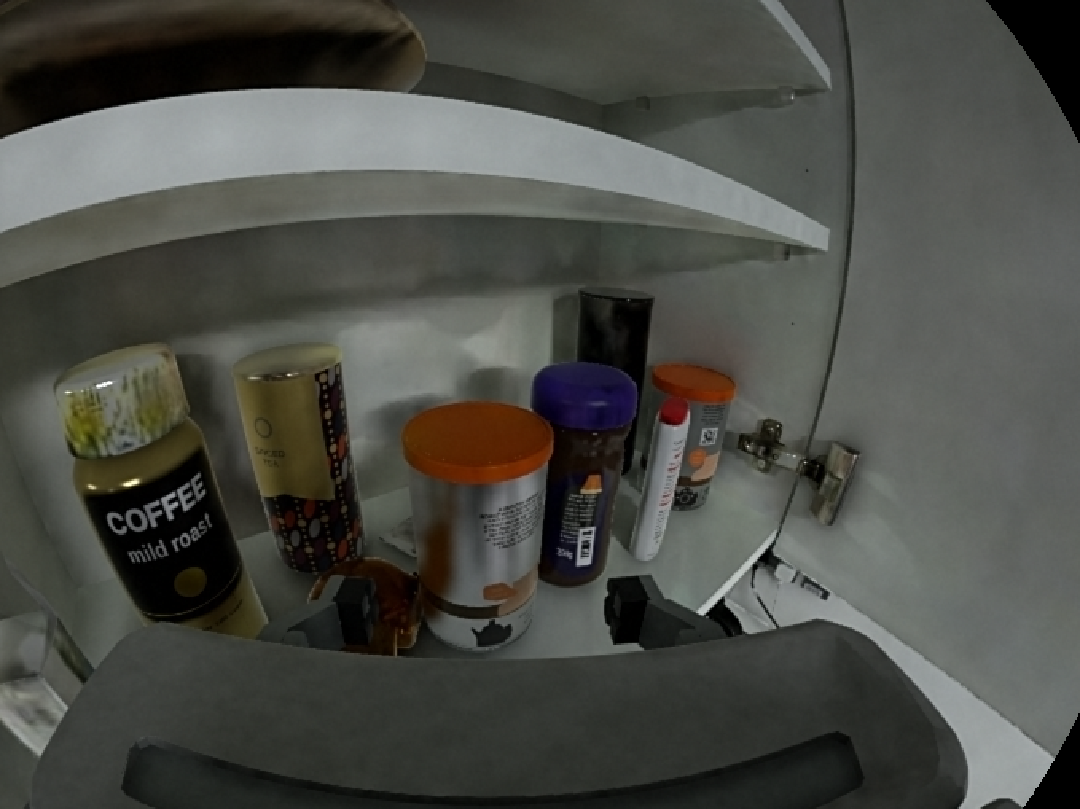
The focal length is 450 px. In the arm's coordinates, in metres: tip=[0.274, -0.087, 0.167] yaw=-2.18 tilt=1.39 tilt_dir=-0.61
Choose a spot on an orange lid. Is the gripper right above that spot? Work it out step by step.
Orange lid: pixel (462, 451)
Spot straight below the gripper: (488, 739)
Gap right in the image ~ -0.013 m
Gap up in the image ~ 0.074 m
Image right, in the arm's axes = (cos(yaw), sin(yaw)) = (cos(-2.18), sin(-2.18)) = (-0.572, -0.820)
Image up, in the arm's axes = (-sin(yaw), cos(yaw)) = (0.820, -0.572)
Move = gap right * image right + gap up * image up = -0.013 * (-0.572, -0.820) + 0.074 * (0.820, -0.572) = (0.068, -0.032) m
Goal = tip + move = (0.274, -0.087) + (0.068, -0.032) = (0.342, -0.119) m
Distance to move = sqrt(0.068**2 + (-0.032)**2) = 0.075 m
Lined up (within 0.02 m)? 0.075 >= 0.02, so no
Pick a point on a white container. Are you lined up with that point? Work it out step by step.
White container: pixel (661, 448)
Spot straight below the gripper: (488, 739)
Gap right in the image ~ 0.114 m
Gap up in the image ~ 0.141 m
Image right, in the arm's axes = (cos(yaw), sin(yaw)) = (cos(-2.18), sin(-2.18)) = (-0.572, -0.820)
Image up, in the arm's axes = (-sin(yaw), cos(yaw)) = (0.820, -0.572)
Move = gap right * image right + gap up * image up = 0.114 * (-0.572, -0.820) + 0.141 * (0.820, -0.572) = (0.050, -0.174) m
Goal = tip + move = (0.274, -0.087) + (0.050, -0.174) = (0.324, -0.261) m
Distance to move = sqrt(0.050**2 + (-0.174)**2) = 0.181 m
Lined up (within 0.02 m)? 0.181 >= 0.02, so no
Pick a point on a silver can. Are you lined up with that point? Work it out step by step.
Silver can: pixel (465, 521)
Spot straight below the gripper: (488, 739)
Gap right in the image ~ -0.012 m
Gap up in the image ~ 0.060 m
Image right, in the arm's axes = (cos(yaw), sin(yaw)) = (cos(-2.18), sin(-2.18)) = (-0.572, -0.820)
Image up, in the arm's axes = (-sin(yaw), cos(yaw)) = (0.820, -0.572)
Move = gap right * image right + gap up * image up = -0.012 * (-0.572, -0.820) + 0.060 * (0.820, -0.572) = (0.056, -0.024) m
Goal = tip + move = (0.274, -0.087) + (0.056, -0.024) = (0.330, -0.111) m
Distance to move = sqrt(0.056**2 + (-0.024)**2) = 0.061 m
Lined up (within 0.02 m)? 0.061 >= 0.02, so no
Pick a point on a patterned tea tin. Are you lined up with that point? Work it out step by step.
Patterned tea tin: pixel (303, 467)
Spot straight below the gripper: (488, 739)
Gap right in the image ~ -0.117 m
Gap up in the image ~ 0.126 m
Image right, in the arm's axes = (cos(yaw), sin(yaw)) = (cos(-2.18), sin(-2.18)) = (-0.572, -0.820)
Image up, in the arm's axes = (-sin(yaw), cos(yaw)) = (0.820, -0.572)
Move = gap right * image right + gap up * image up = -0.117 * (-0.572, -0.820) + 0.126 * (0.820, -0.572) = (0.170, 0.024) m
Goal = tip + move = (0.274, -0.087) + (0.170, 0.024) = (0.444, -0.063) m
Distance to move = sqrt(0.170**2 + 0.024**2) = 0.172 m
Lined up (within 0.02 m)? 0.172 >= 0.02, so no
